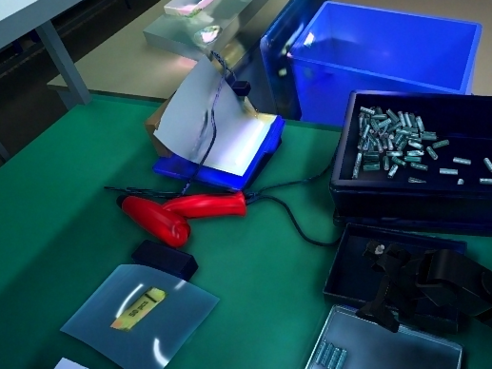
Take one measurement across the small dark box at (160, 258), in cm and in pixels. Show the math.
Actual size ≈ 14.9 cm
Edge pixels: (136, 250), (196, 270)
Size in pixels = √((196 − 136)² + (270 − 250)²) = 63 px
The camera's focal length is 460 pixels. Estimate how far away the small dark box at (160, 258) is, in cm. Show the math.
Distance from the camera = focal length × actual size / size in pixels = 460 × 14.9 / 63 = 108.8 cm
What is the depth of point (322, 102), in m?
1.586
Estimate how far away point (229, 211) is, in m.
1.098
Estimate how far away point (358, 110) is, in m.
1.239
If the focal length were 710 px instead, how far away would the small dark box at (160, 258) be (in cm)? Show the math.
Distance from the camera = focal length × actual size / size in pixels = 710 × 14.9 / 63 = 167.9 cm
